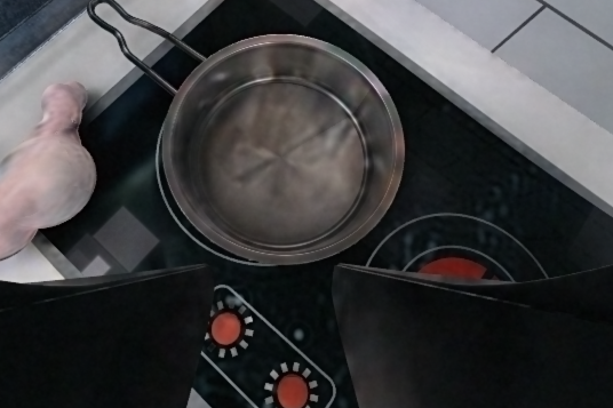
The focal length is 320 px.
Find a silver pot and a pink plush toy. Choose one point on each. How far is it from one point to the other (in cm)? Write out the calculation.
Silver pot: at (277, 190), depth ≈ 15.1 cm
Pink plush toy: at (23, 190), depth ≈ 12.1 cm
Difference across the image ≈ 9.6 cm
Depth difference = 15.1 − 12.1 = 3.0 cm
Total distance = √(difference across the image² + depth difference²) = √(9.6² + 3.0²) = 10.1 cm
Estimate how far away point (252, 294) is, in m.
0.141
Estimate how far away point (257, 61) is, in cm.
15.1
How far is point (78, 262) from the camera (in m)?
0.142
